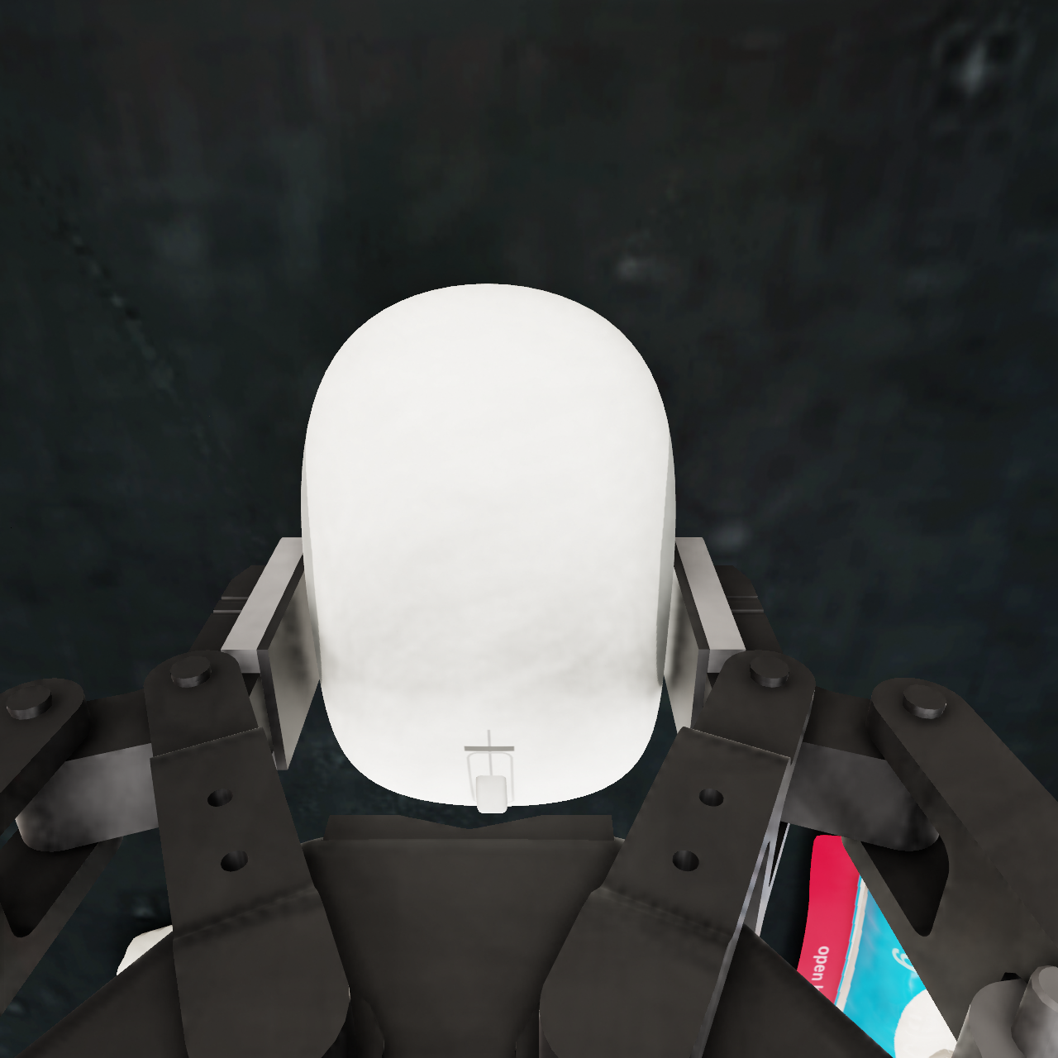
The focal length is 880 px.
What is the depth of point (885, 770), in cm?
10.9
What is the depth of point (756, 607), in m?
0.140
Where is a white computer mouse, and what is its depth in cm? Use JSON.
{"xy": [489, 547], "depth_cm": 12.3}
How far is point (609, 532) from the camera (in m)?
0.125
